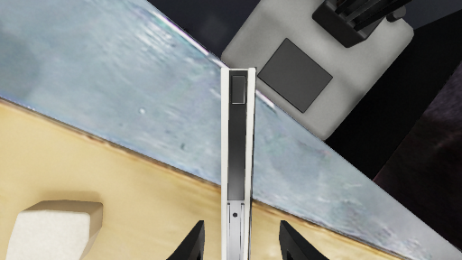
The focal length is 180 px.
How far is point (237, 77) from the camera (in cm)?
9.9
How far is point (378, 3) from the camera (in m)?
0.409
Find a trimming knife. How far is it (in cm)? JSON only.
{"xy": [241, 115], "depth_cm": 10.5}
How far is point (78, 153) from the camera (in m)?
0.113
